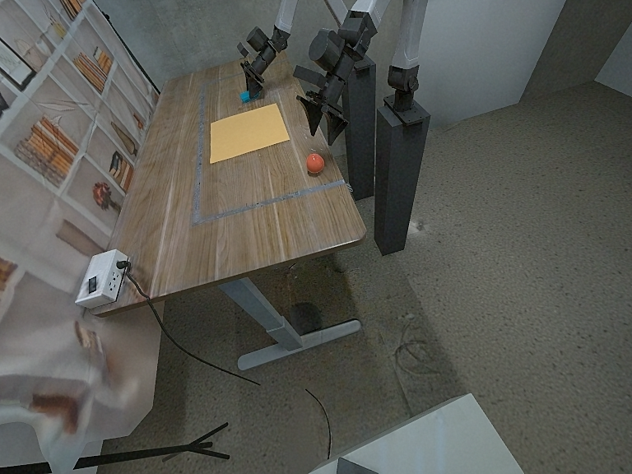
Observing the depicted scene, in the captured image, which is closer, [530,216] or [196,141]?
[196,141]

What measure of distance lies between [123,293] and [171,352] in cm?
99.1

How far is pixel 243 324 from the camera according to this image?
146.9 centimetres

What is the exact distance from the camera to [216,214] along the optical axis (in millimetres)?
774

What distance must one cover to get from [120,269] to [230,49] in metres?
1.421

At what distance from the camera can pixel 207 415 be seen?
1234 millimetres

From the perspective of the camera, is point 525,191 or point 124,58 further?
point 525,191

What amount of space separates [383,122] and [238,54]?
1.122 metres

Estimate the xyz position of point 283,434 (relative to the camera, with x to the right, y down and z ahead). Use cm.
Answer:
(-14.5, 88.3, 113.9)

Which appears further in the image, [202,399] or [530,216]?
[530,216]

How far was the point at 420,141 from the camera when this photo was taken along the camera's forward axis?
961 mm

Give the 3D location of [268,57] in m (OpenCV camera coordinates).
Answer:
(-0.197, -0.750, 1.065)

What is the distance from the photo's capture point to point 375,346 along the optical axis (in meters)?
1.284

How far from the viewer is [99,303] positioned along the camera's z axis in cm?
63.4

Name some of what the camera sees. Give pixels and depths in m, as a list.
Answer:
- white power strip box (100, 285): 0.625 m
- yellow sheet (239, 142): 0.982 m

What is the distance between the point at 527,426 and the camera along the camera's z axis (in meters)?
1.020

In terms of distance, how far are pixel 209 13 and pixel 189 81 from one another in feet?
1.152

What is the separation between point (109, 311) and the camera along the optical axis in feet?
2.095
